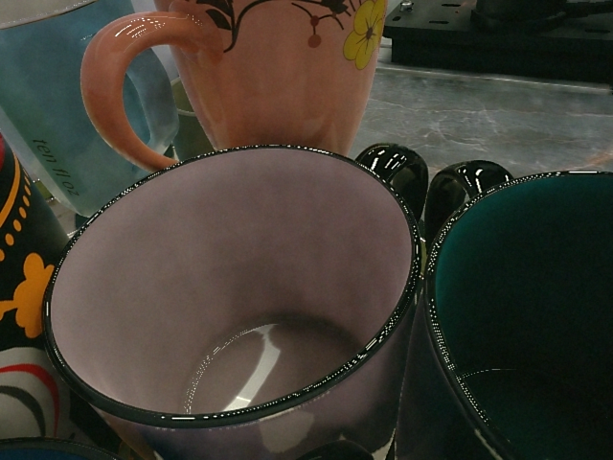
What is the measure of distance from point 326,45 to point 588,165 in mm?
196

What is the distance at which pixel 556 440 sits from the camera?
0.465ft

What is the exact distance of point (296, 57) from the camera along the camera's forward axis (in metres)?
0.135

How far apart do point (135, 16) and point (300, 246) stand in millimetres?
87

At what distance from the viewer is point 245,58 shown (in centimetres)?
13.5

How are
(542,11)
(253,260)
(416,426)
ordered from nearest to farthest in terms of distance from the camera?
(416,426), (253,260), (542,11)

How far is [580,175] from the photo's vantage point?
4.33 inches

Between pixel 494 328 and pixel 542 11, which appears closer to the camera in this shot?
pixel 494 328

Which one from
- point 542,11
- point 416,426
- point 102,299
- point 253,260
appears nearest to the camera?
point 416,426

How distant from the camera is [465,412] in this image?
7.2 cm

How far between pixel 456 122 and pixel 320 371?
0.206 metres

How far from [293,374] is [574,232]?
0.346 ft

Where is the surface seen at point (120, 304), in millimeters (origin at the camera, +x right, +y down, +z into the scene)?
(-54, 22, 132)

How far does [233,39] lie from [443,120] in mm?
210

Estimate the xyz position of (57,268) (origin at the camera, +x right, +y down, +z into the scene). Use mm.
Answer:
(-60, 9, 109)

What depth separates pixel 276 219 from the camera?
0.157 metres

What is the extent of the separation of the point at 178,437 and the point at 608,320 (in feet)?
0.410

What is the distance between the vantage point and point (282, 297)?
0.601 ft

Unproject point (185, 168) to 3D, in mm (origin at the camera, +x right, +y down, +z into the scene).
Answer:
(-37, -19, 139)

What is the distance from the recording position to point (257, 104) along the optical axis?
0.483 feet

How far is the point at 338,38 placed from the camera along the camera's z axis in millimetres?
137

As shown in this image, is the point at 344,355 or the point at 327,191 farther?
the point at 344,355

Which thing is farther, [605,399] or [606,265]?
[605,399]
